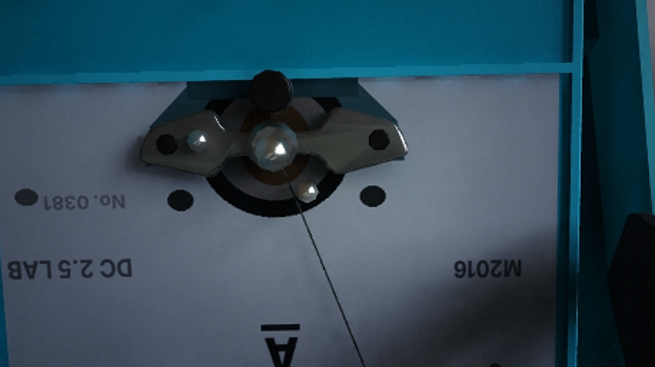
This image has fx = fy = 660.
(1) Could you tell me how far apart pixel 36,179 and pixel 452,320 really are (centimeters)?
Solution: It comes to 6.9 centimeters.
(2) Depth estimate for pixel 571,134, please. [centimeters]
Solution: The depth is 10.1 centimeters.
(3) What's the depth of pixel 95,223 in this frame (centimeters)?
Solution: 10.5 centimeters or so.
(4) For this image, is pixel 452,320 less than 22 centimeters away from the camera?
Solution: Yes.
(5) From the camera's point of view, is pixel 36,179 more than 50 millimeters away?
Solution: Yes.
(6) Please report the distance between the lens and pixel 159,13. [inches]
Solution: 4.0 inches from the camera.
